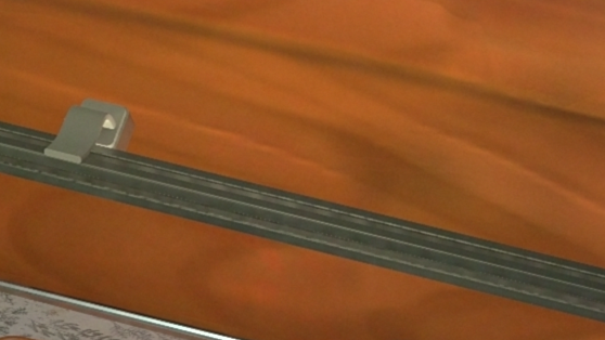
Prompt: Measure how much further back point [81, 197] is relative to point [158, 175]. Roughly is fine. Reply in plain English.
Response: About 1.4 metres.

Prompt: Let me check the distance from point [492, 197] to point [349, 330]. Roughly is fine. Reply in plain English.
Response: My estimate is 0.3 metres.

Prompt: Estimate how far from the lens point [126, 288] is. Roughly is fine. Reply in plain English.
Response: Looks like 5.0 metres.

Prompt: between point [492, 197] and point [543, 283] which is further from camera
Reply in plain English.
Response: The more distant is point [492, 197].

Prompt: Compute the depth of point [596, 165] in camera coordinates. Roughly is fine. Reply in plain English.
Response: Close to 4.7 metres.

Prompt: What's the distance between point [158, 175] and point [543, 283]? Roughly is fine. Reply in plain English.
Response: Somewhere around 0.3 metres.

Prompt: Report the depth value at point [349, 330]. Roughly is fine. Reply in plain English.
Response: Looks like 4.9 metres.

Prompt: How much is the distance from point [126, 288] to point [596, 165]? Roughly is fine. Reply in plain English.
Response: roughly 0.6 metres

